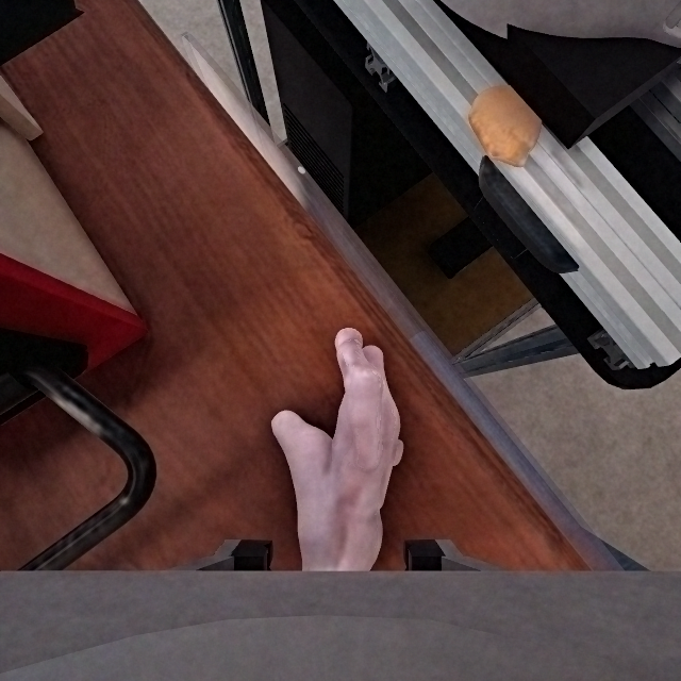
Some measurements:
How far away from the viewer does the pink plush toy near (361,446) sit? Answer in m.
0.141
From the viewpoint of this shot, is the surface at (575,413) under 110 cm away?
yes
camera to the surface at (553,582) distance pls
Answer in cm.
8.1
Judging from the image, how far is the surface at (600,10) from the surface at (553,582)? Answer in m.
0.187
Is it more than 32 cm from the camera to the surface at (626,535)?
yes
